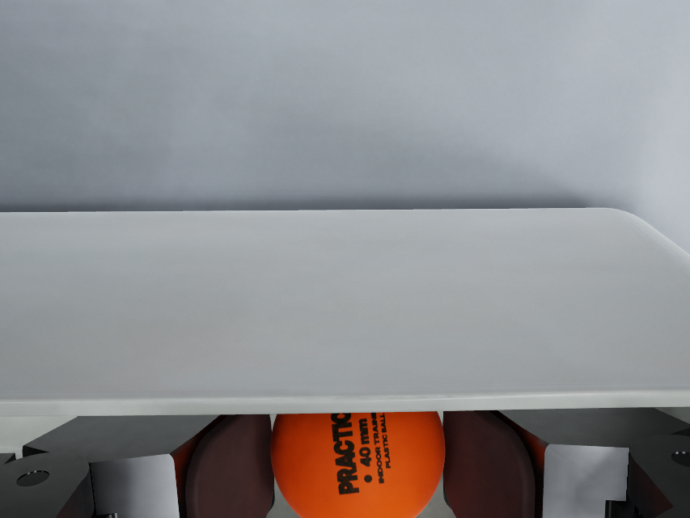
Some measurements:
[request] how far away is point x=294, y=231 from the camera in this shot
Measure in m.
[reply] 0.153 metres.
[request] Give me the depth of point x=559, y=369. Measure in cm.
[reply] 9.7 centimetres.
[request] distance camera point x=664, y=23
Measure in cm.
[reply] 16.3 centimetres.
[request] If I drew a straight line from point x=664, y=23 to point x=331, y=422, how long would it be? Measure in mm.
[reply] 126 millimetres.
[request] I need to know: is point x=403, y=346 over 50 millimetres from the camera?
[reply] Yes.
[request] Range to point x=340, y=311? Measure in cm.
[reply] 11.6 centimetres.
